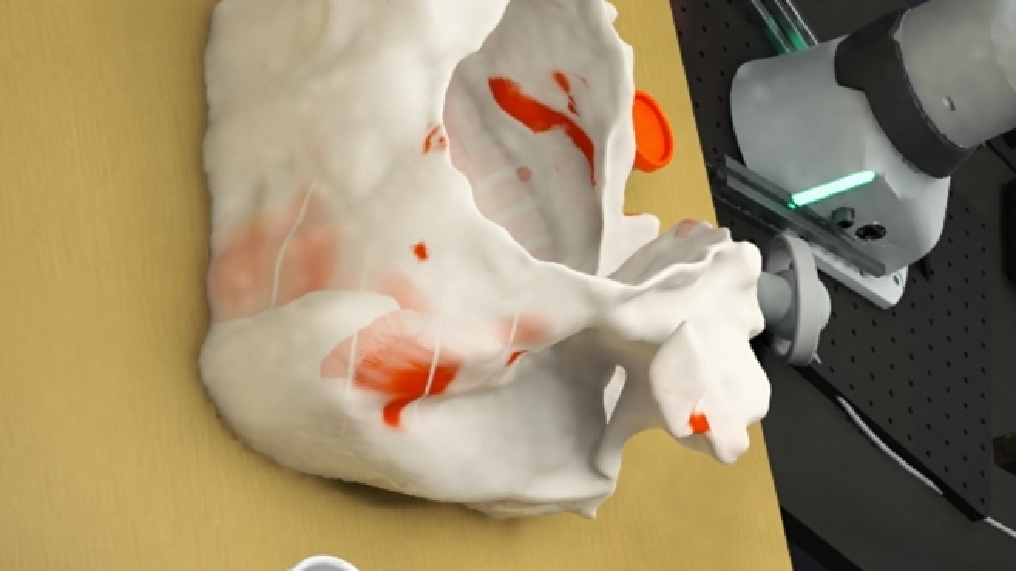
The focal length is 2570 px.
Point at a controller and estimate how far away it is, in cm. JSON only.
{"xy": [791, 331], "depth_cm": 179.3}
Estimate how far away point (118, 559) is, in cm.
115.0
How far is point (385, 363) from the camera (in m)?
1.204
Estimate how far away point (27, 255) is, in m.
1.169
